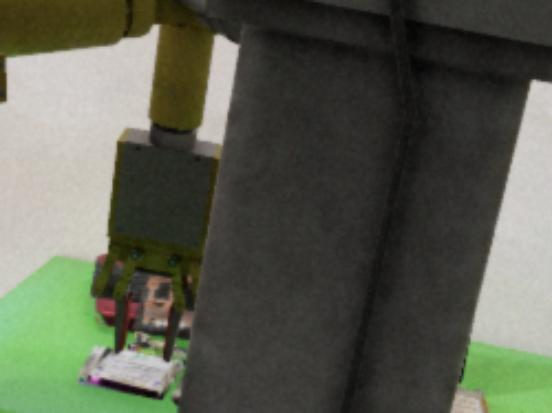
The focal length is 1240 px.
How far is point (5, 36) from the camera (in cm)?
88.7
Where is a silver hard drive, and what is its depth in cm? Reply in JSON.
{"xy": [140, 376], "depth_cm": 115.6}
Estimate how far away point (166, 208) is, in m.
1.107
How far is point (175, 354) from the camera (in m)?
1.272
